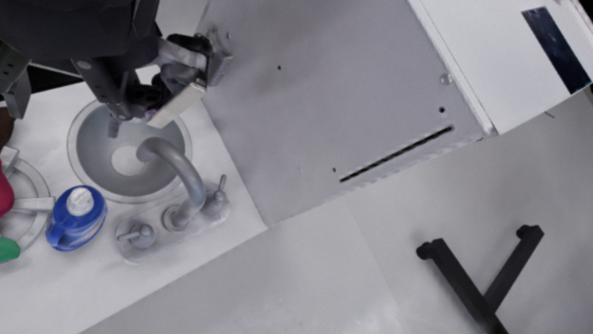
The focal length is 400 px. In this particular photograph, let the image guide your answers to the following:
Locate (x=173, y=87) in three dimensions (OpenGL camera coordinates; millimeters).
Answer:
(-64, 41, -203)

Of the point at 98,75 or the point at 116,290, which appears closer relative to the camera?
the point at 98,75

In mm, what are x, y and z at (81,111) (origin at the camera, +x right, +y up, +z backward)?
(-291, 75, -520)

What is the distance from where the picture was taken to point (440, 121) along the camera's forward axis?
307 mm

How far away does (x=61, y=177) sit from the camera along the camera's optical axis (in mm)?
486

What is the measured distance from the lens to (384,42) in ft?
1.05

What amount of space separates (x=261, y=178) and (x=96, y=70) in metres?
0.39

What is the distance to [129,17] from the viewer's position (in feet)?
0.47

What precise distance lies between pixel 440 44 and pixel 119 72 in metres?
0.22

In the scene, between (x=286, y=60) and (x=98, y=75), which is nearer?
(x=98, y=75)

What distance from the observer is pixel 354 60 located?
1.147 feet

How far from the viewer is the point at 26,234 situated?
0.44 metres

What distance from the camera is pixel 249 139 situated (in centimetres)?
54.4

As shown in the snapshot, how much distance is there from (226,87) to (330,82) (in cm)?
20.5

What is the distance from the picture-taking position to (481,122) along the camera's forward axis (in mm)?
284

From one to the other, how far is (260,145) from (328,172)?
0.425 ft
